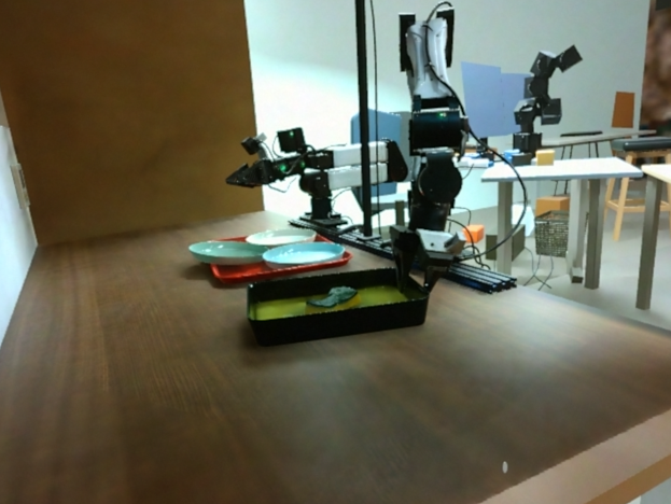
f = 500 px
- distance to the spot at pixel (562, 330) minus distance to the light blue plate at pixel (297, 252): -52.3cm
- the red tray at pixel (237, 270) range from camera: 110.3cm
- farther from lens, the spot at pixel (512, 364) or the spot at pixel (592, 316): the spot at pixel (592, 316)
